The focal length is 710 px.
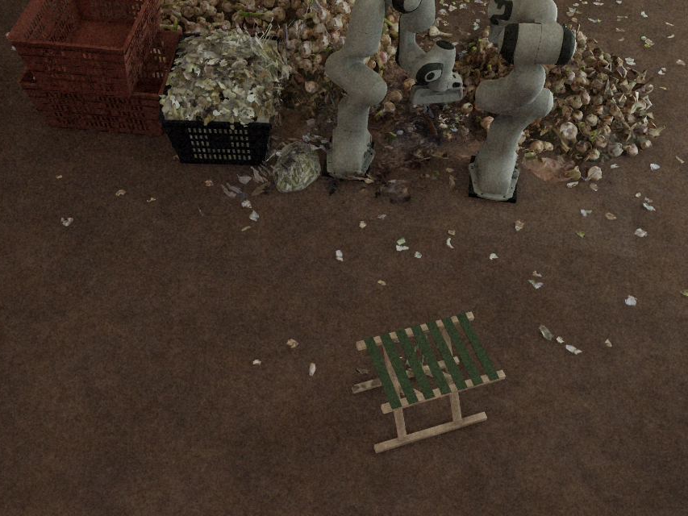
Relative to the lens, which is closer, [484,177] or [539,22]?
[539,22]

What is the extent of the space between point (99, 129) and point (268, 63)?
70.4cm

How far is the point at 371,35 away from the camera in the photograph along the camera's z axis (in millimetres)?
2243

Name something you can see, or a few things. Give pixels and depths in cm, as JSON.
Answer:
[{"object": "red crate", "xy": [95, 52], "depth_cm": 230.4}, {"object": "black plastic crate", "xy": [260, 133], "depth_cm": 245.9}, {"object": "small wooden stool", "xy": [454, 384], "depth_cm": 179.4}]

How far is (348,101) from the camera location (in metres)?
2.429

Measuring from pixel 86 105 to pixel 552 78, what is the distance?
178.6 centimetres

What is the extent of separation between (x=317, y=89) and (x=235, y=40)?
41.4 cm

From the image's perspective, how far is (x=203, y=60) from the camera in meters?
2.435

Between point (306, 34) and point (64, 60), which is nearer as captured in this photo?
point (64, 60)

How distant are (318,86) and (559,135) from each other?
0.967 metres

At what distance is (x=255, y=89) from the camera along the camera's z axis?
2421 mm

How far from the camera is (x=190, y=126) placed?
7.967 ft

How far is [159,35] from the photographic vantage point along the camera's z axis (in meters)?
2.739

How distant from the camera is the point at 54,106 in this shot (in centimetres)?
260.3

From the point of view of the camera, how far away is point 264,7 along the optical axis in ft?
9.536

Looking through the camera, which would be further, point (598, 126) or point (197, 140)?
point (598, 126)

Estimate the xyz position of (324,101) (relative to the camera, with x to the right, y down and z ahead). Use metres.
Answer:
(-0.078, -0.631, 2.856)

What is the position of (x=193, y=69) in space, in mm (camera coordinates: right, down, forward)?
(-522, -655, 2453)
